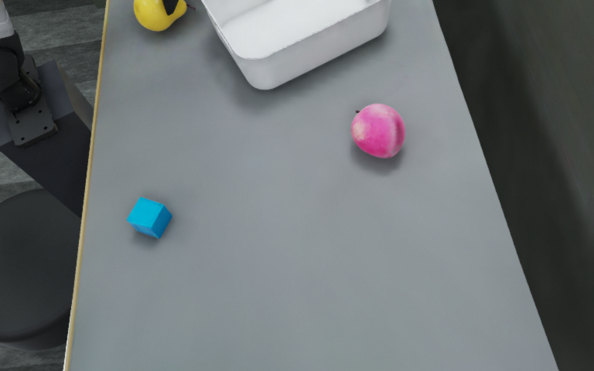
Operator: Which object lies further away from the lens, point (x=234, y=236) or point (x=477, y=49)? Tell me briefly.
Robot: Point (x=477, y=49), it's more distant.
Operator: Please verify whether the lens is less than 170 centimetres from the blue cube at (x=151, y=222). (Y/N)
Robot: Y
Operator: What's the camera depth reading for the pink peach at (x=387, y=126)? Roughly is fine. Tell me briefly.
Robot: 70 centimetres, roughly.
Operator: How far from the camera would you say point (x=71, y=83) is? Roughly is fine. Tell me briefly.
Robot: 98 centimetres.
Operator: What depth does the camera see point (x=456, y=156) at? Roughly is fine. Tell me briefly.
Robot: Maybe 74 centimetres.
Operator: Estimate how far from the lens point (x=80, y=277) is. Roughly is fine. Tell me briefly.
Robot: About 73 centimetres from the camera.
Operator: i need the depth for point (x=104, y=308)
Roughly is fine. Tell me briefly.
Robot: The camera is 70 centimetres from point (x=104, y=308).
